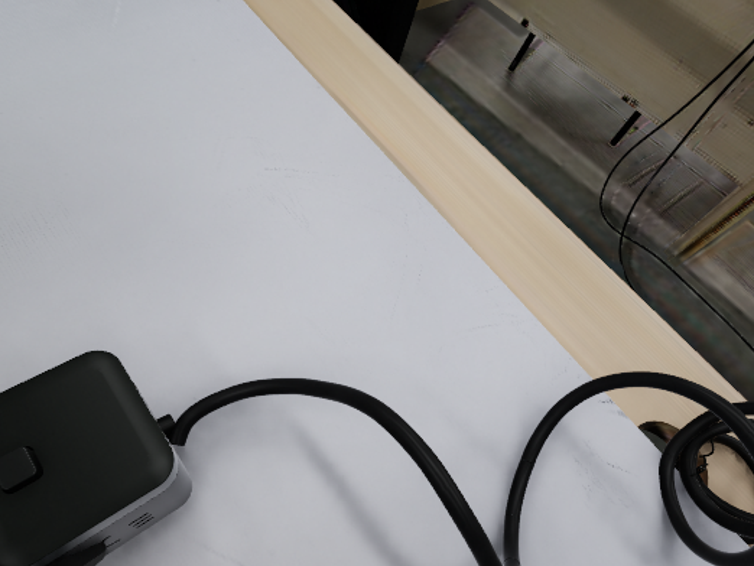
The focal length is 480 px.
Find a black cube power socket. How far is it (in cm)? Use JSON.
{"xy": [111, 478], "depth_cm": 16.3}
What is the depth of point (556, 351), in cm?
29.2
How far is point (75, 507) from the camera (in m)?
0.16
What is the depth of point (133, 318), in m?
0.25
